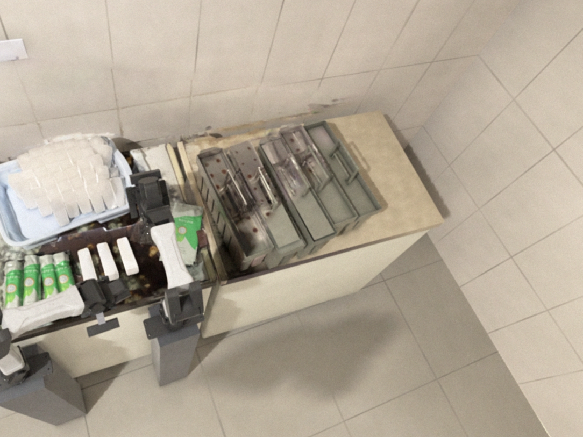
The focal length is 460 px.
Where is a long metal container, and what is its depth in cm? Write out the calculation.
Pixel: (284, 225)
Endpoints: (239, 143), (289, 243)
Span in pixels = √((289 - 239)² + (243 - 143)²) = 112 px
Physical span ≈ 40.5 cm
Distance = focal length × physical span / span in pixels = 460 × 40.5 / 112 = 166.3 cm
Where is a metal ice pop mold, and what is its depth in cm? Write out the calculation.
Pixel: (229, 237)
Endpoints: (203, 149), (258, 264)
Span in pixels = √((258 - 203)² + (264 - 149)²) = 127 px
Physical span ≈ 46.3 cm
Distance = focal length × physical span / span in pixels = 460 × 46.3 / 127 = 167.7 cm
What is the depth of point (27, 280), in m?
1.50
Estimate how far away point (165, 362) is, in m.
1.79
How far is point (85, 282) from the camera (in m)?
1.20
